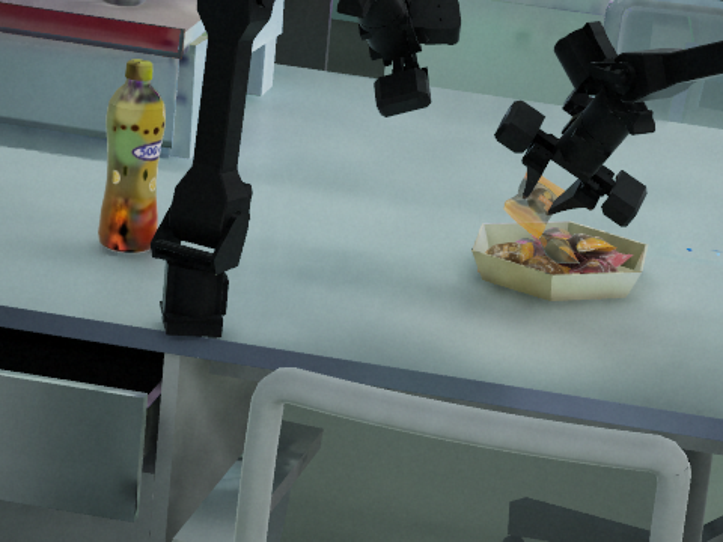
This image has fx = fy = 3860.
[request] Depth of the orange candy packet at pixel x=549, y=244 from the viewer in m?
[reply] 4.49 m
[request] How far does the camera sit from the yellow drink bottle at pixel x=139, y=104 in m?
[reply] 4.43 m
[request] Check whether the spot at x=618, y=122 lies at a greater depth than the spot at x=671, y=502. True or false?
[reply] true
